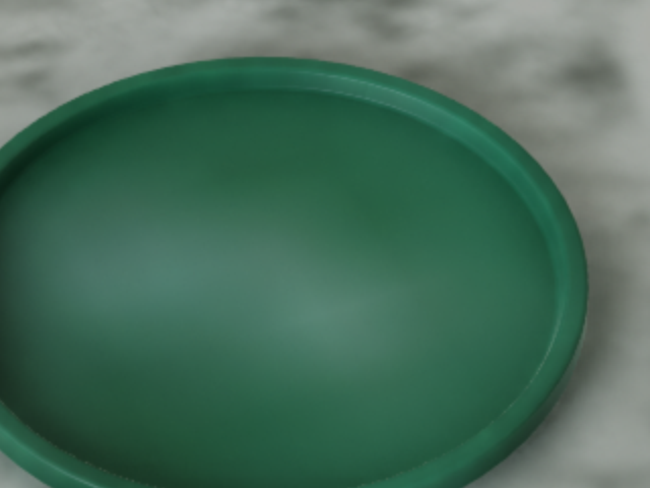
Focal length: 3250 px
Input: Find the depth of point (x=43, y=350).
(1) 8.9 inches
(2) 16.9 inches
(3) 32.1 inches
Output: 2
Input: Estimate the real-world distance between point (x=437, y=196) and the green disc located at (x=386, y=224).
Output: 0.4 inches
Input: Quick one: depth of point (x=437, y=196)?
(1) 26.1 inches
(2) 38.2 inches
(3) 17.7 inches
Output: 3
Input: Not the pixel distance, the real one: how far is point (x=269, y=181) from point (x=43, y=350)?
(1) 2.5 inches
(2) 1.7 inches
Output: 2
Input: I'd like the distance from the camera to the green disc located at (x=386, y=224).
(1) 9.1 inches
(2) 17.6 inches
Output: 2
Input: Point (x=366, y=66): more than 10 inches from the lens or not?
(1) No
(2) Yes
Output: 2
Input: How far is point (x=328, y=442) from me, looking through this camera?
(1) 16.4 inches
(2) 25.8 inches
Output: 1
Input: Depth of point (x=269, y=181) from the viewer?
(1) 17.8 inches
(2) 31.5 inches
Output: 1
